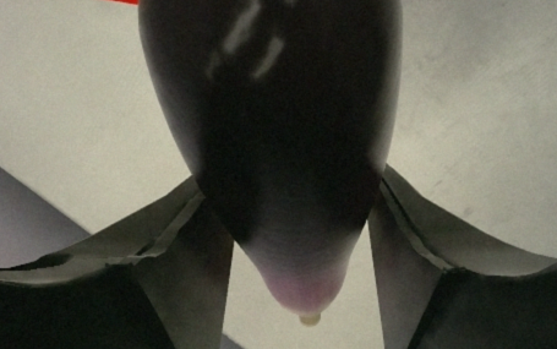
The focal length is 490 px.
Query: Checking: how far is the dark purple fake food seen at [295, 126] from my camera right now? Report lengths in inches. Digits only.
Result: 2.8
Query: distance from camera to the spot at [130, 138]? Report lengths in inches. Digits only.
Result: 17.4
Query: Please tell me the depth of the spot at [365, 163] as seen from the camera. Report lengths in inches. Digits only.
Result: 3.5
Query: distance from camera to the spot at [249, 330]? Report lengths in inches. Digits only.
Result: 20.7
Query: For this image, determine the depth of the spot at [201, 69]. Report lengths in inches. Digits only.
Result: 2.7
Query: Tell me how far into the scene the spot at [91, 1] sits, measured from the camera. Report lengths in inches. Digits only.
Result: 15.2
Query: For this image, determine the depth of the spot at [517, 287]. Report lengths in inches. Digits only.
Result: 1.8
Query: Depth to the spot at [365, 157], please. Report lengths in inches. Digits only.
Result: 3.5
